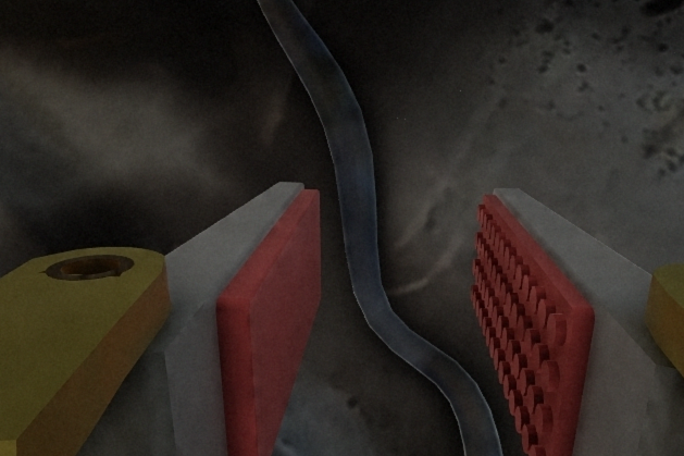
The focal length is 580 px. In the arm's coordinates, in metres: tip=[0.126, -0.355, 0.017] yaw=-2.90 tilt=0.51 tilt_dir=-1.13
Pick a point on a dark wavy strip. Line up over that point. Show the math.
Dark wavy strip: at (440, 368)
Where the gripper would land: (414, 293)
Gap right in the picture ≈ 0.008 m
Gap up in the picture ≈ -0.021 m
Picture right, in the arm's axes = (cos(yaw), sin(yaw)) = (cos(-2.90), sin(-2.90)) = (-0.971, -0.239)
Picture up, in the arm's axes = (-sin(yaw), cos(yaw)) = (0.239, -0.971)
Move = gap right * picture right + gap up * picture up = 0.008 * (-0.971, -0.239) + (-0.021) * (0.239, -0.971) = (-0.013, 0.018) m
Goal = tip + move = (0.126, -0.355) + (-0.013, 0.018) = (0.113, -0.337) m
Length of the move = sqrt((-0.013)^2 + 0.018^2) = 0.022 m
Already lined up (within 0.02 m)? 0.022 >= 0.02, so no
